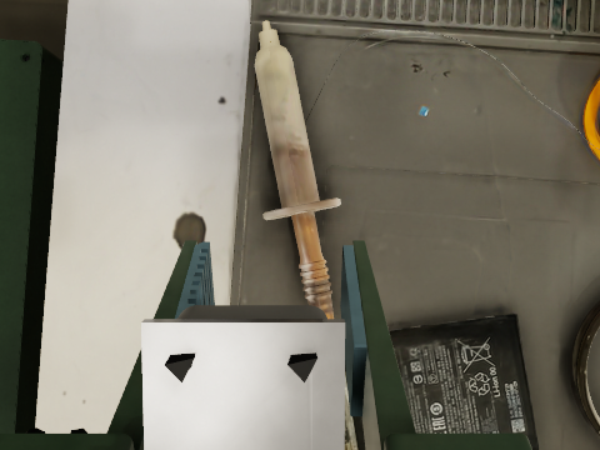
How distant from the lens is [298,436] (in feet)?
0.28

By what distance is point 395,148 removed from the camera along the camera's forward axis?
299 millimetres

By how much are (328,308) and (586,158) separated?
0.461 feet

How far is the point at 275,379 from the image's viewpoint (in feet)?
0.28

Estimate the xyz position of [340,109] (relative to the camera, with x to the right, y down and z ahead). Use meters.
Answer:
(0.019, -0.054, 0.300)

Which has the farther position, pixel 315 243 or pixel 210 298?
pixel 315 243

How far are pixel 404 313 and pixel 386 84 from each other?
4.25 inches

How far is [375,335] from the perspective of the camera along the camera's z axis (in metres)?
0.15

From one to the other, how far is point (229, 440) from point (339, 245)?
0.22m

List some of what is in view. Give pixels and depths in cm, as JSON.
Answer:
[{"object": "pale syringe", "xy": [274, 104], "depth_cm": 28.3}, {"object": "brown tape roll", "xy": [589, 416], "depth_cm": 28.4}]

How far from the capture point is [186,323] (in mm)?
84

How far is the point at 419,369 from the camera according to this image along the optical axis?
0.29 metres

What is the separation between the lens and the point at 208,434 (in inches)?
3.38

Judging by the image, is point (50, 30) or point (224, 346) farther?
point (50, 30)

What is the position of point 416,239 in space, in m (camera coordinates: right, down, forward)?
(0.055, 0.007, 0.299)

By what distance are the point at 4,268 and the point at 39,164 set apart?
13.5cm

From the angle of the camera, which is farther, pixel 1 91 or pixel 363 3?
pixel 1 91

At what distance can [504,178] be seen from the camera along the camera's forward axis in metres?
0.30
